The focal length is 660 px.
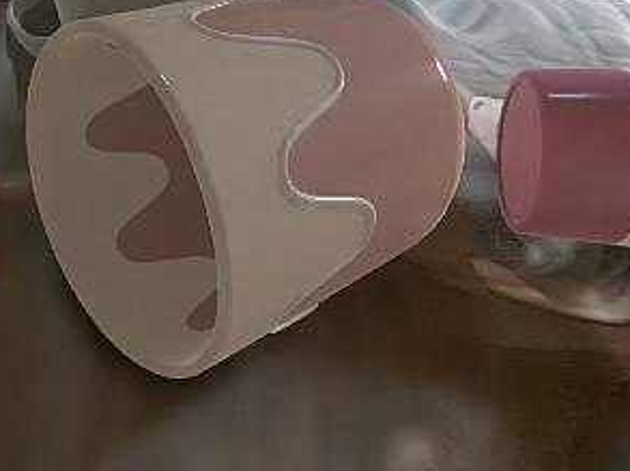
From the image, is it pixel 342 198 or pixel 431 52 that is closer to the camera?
pixel 342 198

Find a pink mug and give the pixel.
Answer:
(170, 143)

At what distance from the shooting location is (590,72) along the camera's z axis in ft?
0.723

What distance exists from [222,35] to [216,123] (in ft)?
0.075

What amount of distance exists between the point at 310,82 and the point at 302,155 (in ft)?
0.055

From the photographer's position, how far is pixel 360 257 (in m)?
0.153

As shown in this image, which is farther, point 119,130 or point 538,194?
point 538,194

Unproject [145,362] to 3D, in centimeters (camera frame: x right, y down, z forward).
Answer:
(-4.1, 3.1, 15.5)

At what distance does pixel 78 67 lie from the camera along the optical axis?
0.510ft

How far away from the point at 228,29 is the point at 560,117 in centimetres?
12.4

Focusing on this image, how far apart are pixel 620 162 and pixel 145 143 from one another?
152mm

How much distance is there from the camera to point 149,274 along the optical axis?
0.600 ft

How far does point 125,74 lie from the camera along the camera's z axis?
6.75 inches

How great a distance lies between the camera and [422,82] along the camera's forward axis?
15.7 cm

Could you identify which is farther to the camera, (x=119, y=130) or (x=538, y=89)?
(x=538, y=89)

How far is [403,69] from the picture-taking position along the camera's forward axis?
15.4cm

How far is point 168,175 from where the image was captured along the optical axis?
0.650 ft

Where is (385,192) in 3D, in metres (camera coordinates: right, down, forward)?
(0.016, -0.010, 0.149)
